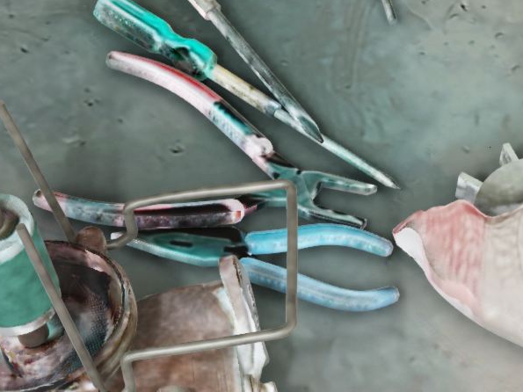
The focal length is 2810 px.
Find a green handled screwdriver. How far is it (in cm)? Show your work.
Location: (165, 41)
Endpoints: (97, 0), (396, 182)
Apparent size = sqrt((396 - 97)^2 + (182 - 0)^2) = 350 px
Actual size ≈ 21.8 cm
Depth = focal length * actual size / apparent size = 2810 * 21.8 / 350 = 175.0 cm
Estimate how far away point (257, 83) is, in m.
1.715
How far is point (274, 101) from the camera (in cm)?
169.0
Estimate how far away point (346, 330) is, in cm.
160.6
